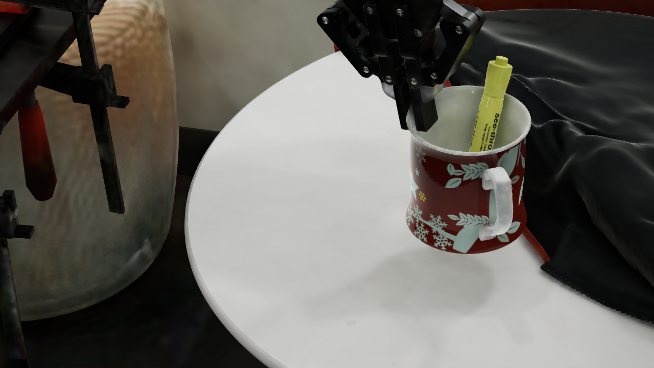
Query: What's the distance from my viewpoint to the yellow marker at pixel x=490, y=123, in feet? Digits only.
Result: 4.3
Query: Compute the depth of the point at x=543, y=36 in camera coordinates. Use feet. Digits only.
Result: 5.4
Query: Verify: the point at x=77, y=180 has smaller depth from the camera than the point at x=617, y=192.
Result: No
Query: is the camera less than 9 feet away from the point at x=571, y=237
Result: Yes
